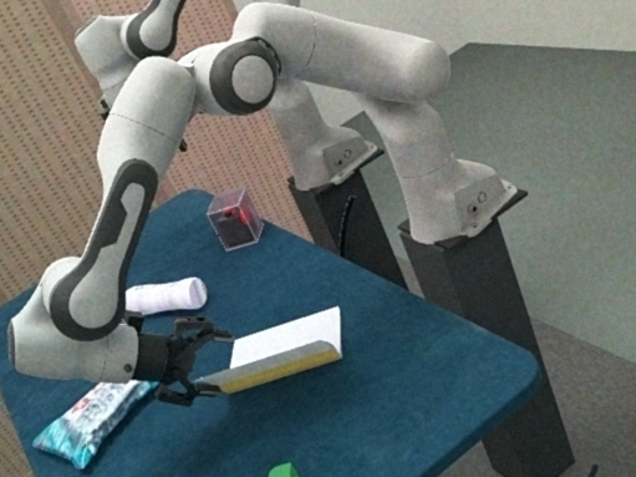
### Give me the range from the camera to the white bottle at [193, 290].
The camera is 5 feet from the white bottle at [193, 290].

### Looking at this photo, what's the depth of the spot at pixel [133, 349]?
Estimated at 4 feet.

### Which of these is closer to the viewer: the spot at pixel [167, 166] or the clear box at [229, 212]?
The spot at pixel [167, 166] is the nearer one.

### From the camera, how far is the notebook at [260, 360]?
The notebook at [260, 360] sits about 4 feet away.

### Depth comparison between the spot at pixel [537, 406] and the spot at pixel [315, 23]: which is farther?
The spot at pixel [537, 406] is deeper.

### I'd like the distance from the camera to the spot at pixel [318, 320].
Roughly 5 feet from the viewpoint.

